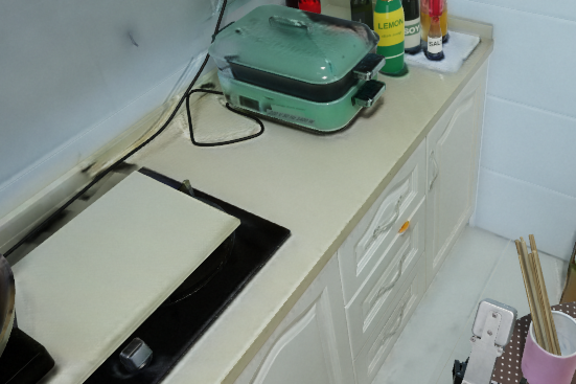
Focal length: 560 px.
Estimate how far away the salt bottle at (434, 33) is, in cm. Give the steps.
True size: about 12.0 cm
Endpoints: (434, 16), (434, 58)
Apparent size = 58 - 16 = 42 px
Depth = focal length * true size / apparent size = 560 * 12.0 / 42 = 160.0 cm
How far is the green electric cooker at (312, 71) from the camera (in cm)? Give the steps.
True size: about 44.0 cm
Endpoints: (208, 49), (385, 87)
Apparent size = sqrt((385 - 208)^2 + (87 - 49)^2) = 181 px
Depth = focal length * true size / apparent size = 560 * 44.0 / 181 = 136.1 cm
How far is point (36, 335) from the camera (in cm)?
86.4
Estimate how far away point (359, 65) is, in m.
1.272
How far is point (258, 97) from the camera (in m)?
1.350
